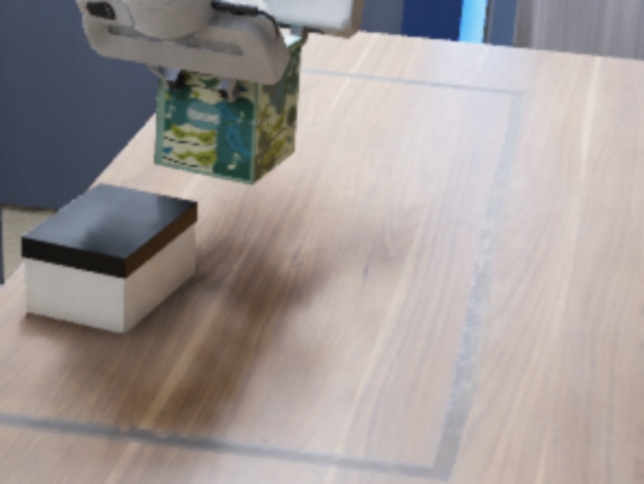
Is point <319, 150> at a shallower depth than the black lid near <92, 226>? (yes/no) no
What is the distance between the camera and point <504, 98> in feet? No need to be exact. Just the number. 8
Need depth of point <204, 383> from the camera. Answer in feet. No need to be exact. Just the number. 5
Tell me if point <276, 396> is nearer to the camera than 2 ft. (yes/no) no
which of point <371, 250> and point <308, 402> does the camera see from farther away point <371, 250>
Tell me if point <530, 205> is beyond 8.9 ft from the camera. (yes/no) no
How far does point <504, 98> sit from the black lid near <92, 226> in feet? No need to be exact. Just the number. 3
